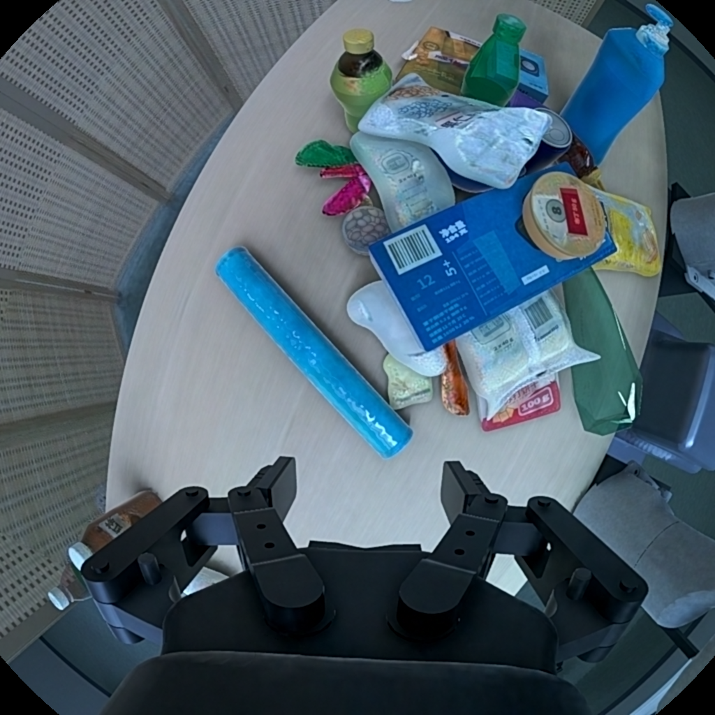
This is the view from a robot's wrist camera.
the blue tube seen at 236,272 distance from lens:
0.325 m
the blue box seen at 461,288 camera range:
0.251 m
range to the green bottle seen at 360,92:
0.249 m
the blue pump bottle seen at 585,112 depth:
0.255 m
distance from camera to the surface at 251,89:
0.912 m
